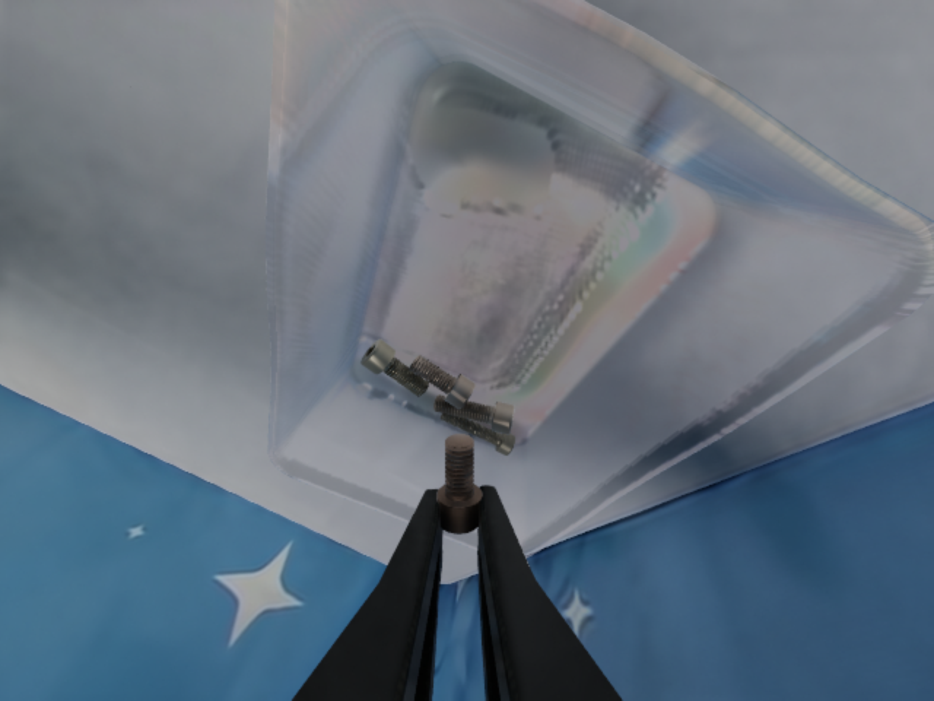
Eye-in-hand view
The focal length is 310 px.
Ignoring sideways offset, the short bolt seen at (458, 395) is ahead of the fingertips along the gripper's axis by 3.9cm.
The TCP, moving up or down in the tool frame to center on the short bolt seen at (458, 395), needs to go 1.1cm up.
